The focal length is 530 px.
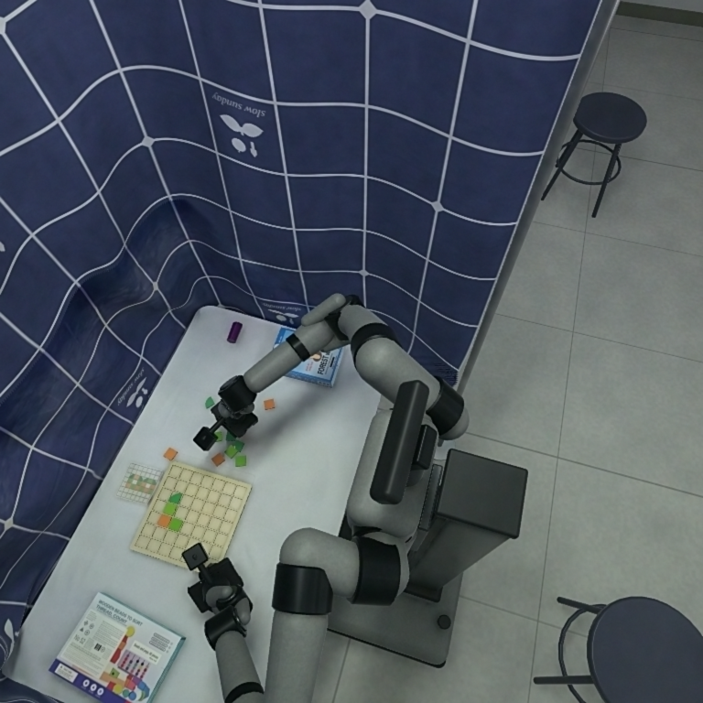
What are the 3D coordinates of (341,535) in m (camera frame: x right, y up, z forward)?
(-0.032, -0.611, 1.775)

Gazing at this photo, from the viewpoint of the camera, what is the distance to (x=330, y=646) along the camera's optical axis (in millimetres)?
1798

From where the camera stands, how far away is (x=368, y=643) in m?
1.715

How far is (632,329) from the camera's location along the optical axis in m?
2.373

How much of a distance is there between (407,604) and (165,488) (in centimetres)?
86.5

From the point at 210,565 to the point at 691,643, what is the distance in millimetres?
1245

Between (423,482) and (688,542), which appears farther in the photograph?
(688,542)

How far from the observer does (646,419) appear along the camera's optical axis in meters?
2.167

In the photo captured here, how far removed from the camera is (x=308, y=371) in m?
1.433

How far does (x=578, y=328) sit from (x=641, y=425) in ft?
1.600

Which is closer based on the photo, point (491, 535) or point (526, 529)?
point (491, 535)

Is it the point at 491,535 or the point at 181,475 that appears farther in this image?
the point at 181,475

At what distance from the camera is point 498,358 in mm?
2315

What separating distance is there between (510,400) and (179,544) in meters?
1.459

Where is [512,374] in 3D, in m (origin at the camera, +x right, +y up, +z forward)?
(0.686, -0.100, 2.275)

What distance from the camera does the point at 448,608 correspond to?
5.488 feet

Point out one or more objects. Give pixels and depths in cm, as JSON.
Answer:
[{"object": "pattern card", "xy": [140, 480], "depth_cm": 133.2}, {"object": "colorful game box", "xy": [107, 654], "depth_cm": 112.2}, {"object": "wooden grid board", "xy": [218, 502], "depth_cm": 129.8}]

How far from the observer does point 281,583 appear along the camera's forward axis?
754 mm
